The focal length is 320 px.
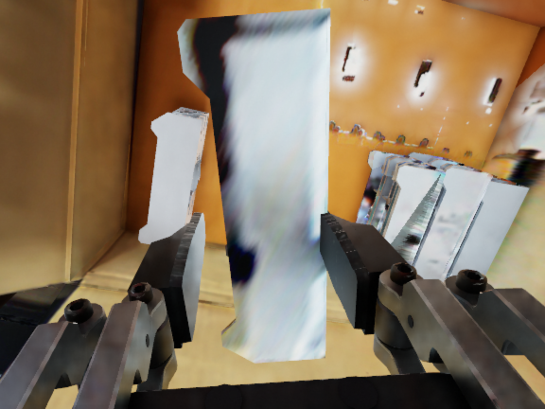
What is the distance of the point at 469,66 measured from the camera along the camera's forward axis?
36.6 centimetres

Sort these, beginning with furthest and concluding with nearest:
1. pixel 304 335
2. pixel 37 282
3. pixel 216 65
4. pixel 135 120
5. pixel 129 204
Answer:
1. pixel 129 204
2. pixel 135 120
3. pixel 37 282
4. pixel 304 335
5. pixel 216 65

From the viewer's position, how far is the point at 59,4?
19.4 cm

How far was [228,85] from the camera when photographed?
98 mm

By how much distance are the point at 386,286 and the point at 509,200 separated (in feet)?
1.10

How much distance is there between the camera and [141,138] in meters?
0.35

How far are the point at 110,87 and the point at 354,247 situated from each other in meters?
0.27

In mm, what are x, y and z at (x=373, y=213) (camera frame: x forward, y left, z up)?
(393, -116, -10)

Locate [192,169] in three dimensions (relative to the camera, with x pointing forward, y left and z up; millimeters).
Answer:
(301, 76, 33)

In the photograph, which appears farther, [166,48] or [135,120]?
[135,120]

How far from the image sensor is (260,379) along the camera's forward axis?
21.9 centimetres

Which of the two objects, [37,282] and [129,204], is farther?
[129,204]

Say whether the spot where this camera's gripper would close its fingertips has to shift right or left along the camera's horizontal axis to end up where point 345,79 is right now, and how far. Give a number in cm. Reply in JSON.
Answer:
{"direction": "right", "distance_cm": 8.4}

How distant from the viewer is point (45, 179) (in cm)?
22.8

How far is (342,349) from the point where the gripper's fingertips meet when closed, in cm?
17.8

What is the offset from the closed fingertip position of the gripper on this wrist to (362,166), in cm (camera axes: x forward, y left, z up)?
(25.1, -11.1, 5.1)

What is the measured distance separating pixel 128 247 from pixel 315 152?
304mm

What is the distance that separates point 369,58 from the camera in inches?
13.86

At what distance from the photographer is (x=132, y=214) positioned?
0.39 meters

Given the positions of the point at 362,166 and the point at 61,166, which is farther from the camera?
the point at 362,166

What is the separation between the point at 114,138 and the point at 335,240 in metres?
0.28

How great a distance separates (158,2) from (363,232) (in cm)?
32.7

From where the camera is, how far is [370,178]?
0.40 m

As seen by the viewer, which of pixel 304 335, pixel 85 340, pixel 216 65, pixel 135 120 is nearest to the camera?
pixel 85 340

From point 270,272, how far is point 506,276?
0.33 m

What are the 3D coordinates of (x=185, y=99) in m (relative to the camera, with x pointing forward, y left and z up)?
(0.346, 0.095, 0.114)

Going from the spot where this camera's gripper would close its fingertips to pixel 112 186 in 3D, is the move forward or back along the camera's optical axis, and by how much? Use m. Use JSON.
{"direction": "forward", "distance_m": 0.186}
